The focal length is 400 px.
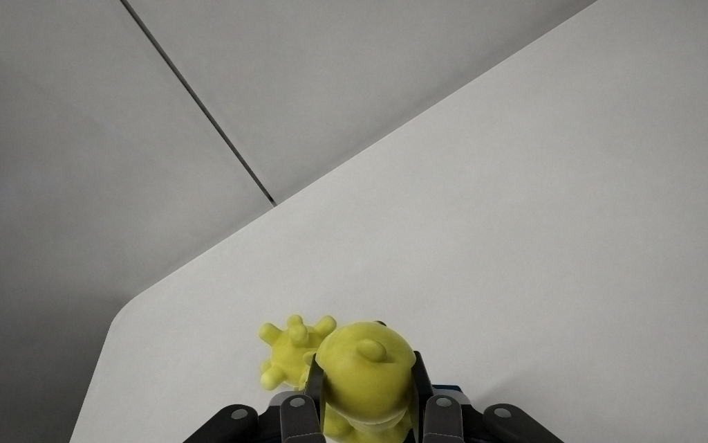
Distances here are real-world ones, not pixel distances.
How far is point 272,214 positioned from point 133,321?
0.857ft

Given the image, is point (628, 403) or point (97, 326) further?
point (97, 326)

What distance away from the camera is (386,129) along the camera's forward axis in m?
0.682

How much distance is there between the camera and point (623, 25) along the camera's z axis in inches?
22.87

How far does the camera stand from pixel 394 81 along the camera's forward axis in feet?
2.140

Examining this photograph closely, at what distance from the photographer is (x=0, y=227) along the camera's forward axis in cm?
56.8

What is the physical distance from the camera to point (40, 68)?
0.507m

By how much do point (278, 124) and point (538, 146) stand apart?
0.375 metres

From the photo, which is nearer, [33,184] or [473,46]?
[33,184]

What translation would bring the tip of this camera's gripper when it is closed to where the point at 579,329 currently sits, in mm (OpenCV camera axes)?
(149, 5, 91)

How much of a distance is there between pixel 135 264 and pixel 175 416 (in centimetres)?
32.9

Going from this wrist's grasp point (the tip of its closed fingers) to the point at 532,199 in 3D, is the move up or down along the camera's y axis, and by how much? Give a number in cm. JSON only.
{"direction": "up", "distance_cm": 9.1}

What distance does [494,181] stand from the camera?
0.447 meters

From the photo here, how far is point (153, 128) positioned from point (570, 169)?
53.9 centimetres

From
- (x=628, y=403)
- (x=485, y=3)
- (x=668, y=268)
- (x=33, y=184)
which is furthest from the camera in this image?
(x=485, y=3)

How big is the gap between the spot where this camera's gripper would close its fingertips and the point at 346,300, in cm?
22.8

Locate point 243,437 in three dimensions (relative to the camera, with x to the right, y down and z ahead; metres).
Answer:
(-0.034, 0.067, 0.125)

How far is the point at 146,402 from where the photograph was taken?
0.440 metres

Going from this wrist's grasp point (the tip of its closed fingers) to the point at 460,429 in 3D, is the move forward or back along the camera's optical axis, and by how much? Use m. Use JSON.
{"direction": "back", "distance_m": 0.060}

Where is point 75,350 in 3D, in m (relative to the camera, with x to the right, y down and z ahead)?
(-0.471, 0.218, 0.680)

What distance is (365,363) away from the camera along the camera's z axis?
0.158 meters

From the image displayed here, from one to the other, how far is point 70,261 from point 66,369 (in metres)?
0.214

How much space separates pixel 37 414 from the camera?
0.708m

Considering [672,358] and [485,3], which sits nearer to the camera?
[672,358]

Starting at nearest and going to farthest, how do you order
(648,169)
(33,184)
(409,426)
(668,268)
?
(409,426) < (668,268) < (648,169) < (33,184)

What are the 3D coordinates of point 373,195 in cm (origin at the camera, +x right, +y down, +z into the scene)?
(2.7, -3.5, 54.9)

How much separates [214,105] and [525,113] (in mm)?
433
